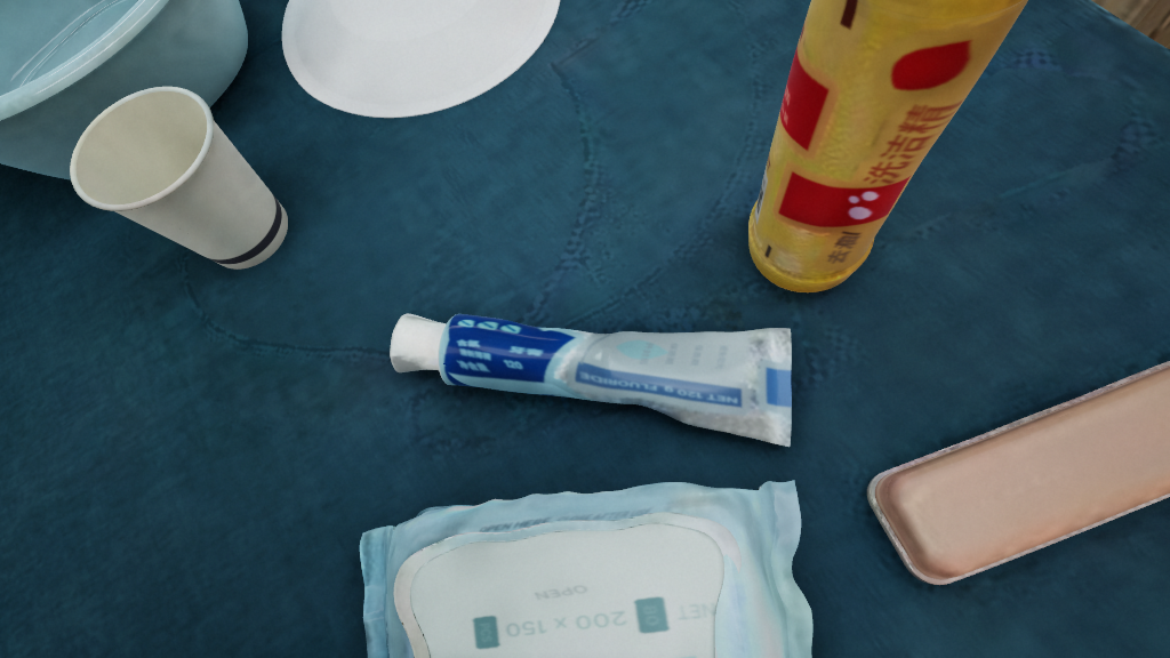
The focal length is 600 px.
Query: Can I get the width of the paper cup?
Result: Maybe 2.6 in.
